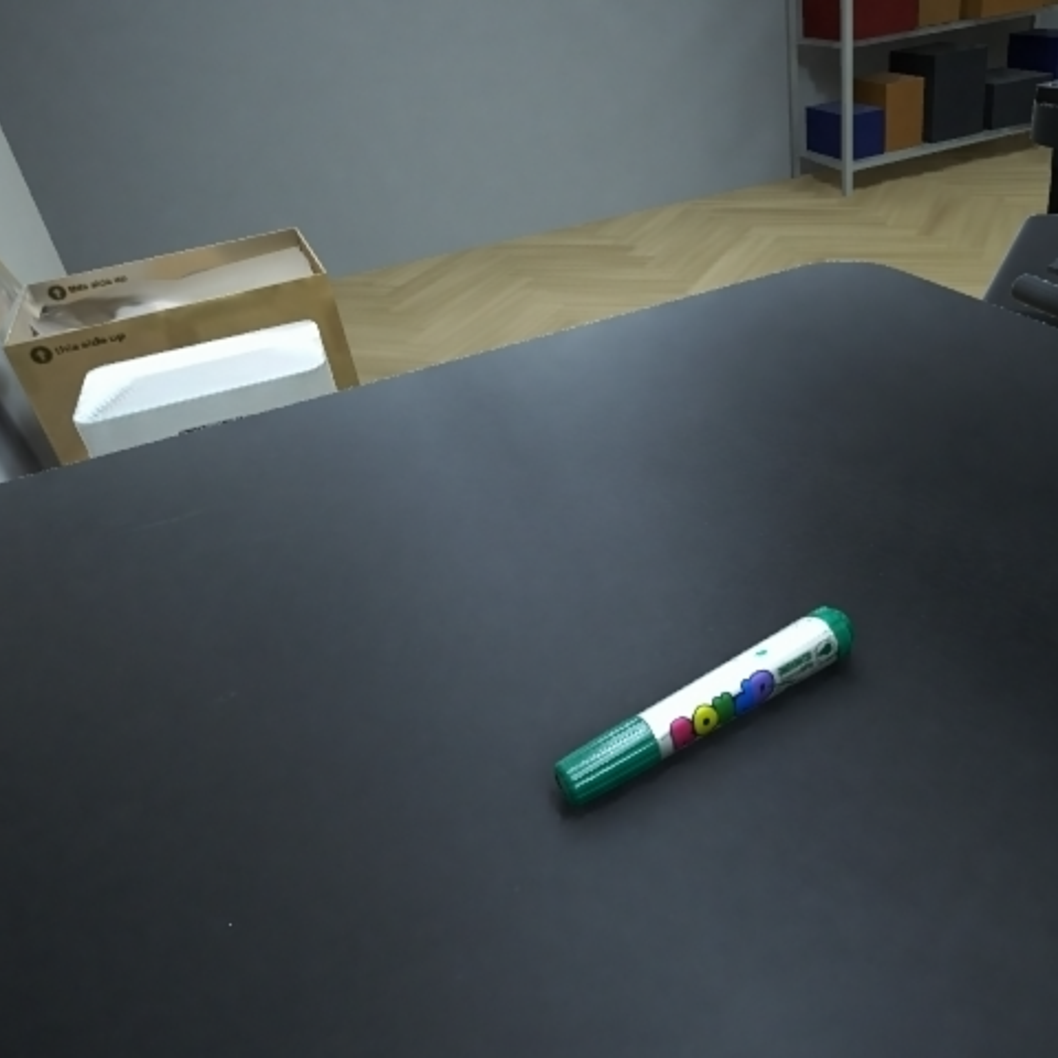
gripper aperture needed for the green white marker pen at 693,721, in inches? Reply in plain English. 0.7 inches or so.
